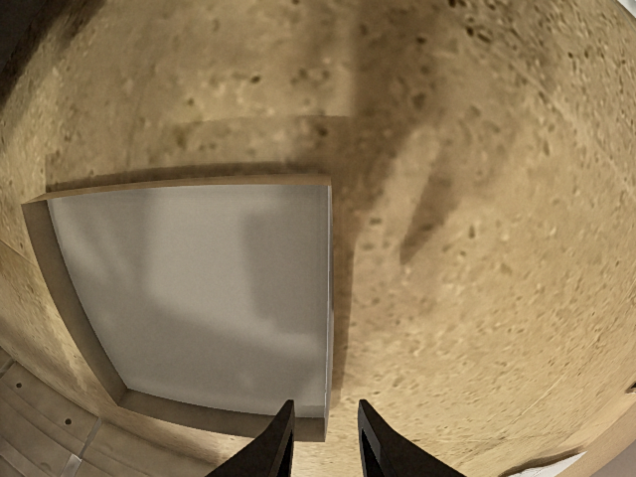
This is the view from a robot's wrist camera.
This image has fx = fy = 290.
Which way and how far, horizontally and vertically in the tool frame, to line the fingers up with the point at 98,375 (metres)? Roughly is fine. Left by 0.20 metres, then down by 0.05 metres
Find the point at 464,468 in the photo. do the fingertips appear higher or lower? Higher
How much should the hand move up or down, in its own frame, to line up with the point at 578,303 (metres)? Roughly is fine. Up by 0.02 metres
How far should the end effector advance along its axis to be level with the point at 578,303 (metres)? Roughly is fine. About 0.04 metres
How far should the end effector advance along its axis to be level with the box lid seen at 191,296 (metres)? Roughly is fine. About 0.05 metres
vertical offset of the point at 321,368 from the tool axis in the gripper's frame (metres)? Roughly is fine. Down by 0.02 metres
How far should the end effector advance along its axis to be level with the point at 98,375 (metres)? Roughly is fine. About 0.05 metres
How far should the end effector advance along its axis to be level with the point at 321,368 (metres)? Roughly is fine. About 0.06 metres
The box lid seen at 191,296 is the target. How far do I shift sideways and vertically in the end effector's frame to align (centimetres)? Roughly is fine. Left by 8 centimetres, then up by 4 centimetres
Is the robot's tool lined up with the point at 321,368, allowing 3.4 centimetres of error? Yes
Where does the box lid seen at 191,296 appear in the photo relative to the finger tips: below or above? Above
